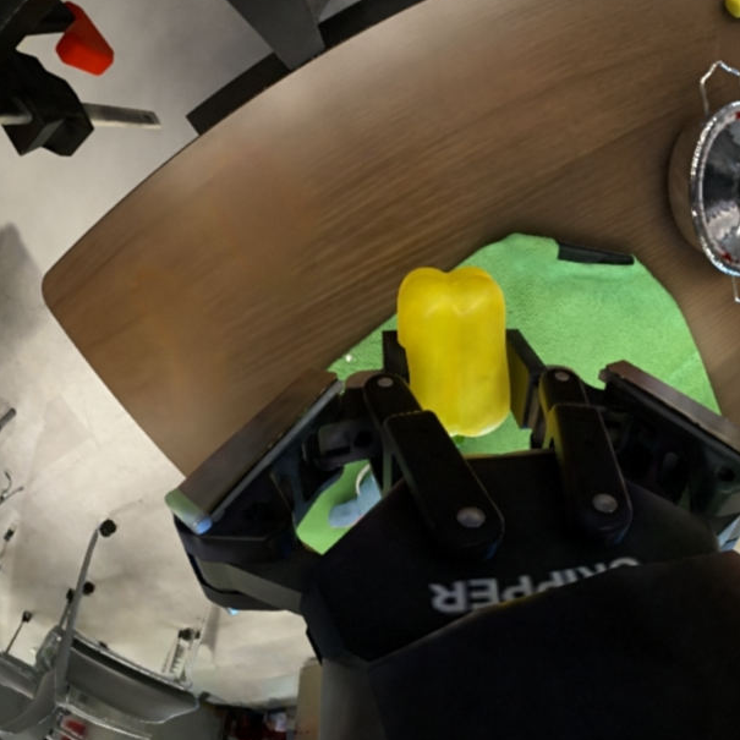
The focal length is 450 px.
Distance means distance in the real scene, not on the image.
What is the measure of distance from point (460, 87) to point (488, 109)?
17 millimetres

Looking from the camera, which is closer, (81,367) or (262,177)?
(262,177)

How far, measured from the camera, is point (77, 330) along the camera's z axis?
0.774 feet

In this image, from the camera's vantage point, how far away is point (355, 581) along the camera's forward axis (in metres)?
0.070

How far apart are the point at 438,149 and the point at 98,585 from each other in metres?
2.006

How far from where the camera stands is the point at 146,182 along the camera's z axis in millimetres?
199

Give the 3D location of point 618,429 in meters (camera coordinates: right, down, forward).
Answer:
(0.073, 0.019, 0.119)

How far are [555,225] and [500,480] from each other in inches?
6.77

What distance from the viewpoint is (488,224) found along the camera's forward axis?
21.4 cm

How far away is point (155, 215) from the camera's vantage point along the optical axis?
0.681 feet

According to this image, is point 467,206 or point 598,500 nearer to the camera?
point 598,500

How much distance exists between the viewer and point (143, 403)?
10.19 inches

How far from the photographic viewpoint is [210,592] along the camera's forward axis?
0.281ft

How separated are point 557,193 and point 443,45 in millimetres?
94

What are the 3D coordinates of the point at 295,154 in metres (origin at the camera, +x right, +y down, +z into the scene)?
(-0.036, -0.102, 0.197)

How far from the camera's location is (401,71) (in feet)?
0.588

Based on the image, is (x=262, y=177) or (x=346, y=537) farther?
(x=262, y=177)
